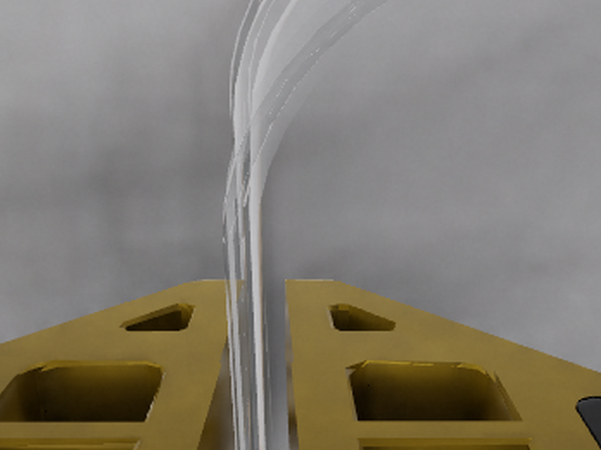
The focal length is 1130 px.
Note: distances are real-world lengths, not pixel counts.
the spot at x=38, y=107 → the spot at x=121, y=397 length	4.0 cm.
depth gap the spot at x=303, y=288 vs the spot at x=301, y=425	2.6 cm.
depth at the spot at x=121, y=397	8.8 cm.
depth of the spot at x=38, y=107	11.7 cm.
the spot at x=83, y=164 distance from viewpoint	12.2 cm.
depth of the spot at x=132, y=318	9.5 cm.
